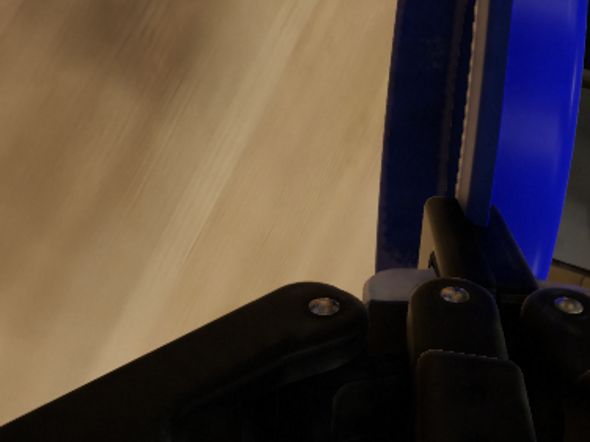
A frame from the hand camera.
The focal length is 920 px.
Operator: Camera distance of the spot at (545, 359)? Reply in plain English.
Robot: 0.117 meters, roughly.
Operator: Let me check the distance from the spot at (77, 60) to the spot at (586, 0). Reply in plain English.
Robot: Estimated: 0.225 meters.
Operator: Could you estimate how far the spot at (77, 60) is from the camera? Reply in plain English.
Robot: 0.352 meters, roughly.
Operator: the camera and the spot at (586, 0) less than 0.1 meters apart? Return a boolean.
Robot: false
